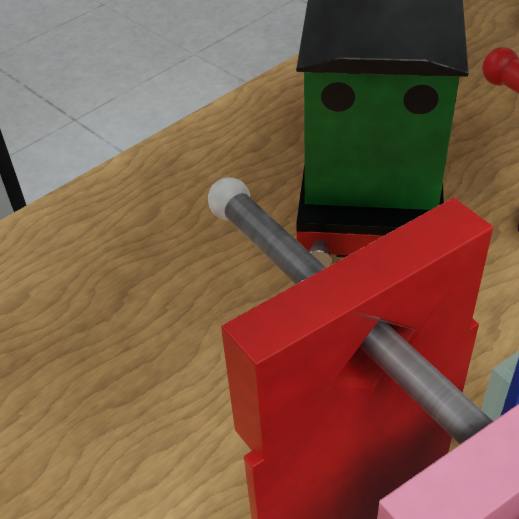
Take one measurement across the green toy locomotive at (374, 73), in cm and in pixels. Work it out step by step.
Real span: about 4.6 cm
Edge pixels: (296, 70), (458, 78)
Span in the image = sqrt((458 - 296)^2 + (78 - 70)^2) = 162 px
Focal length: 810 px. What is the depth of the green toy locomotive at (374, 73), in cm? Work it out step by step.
Distance = focal length * real span / span in the image = 810 * 4.6 / 162 = 23.0 cm
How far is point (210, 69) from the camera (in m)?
2.087
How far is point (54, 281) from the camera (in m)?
0.304
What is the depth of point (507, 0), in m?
0.423
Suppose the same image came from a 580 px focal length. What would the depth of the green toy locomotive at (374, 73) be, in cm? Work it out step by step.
Distance = focal length * real span / span in the image = 580 * 4.6 / 162 = 16.5 cm
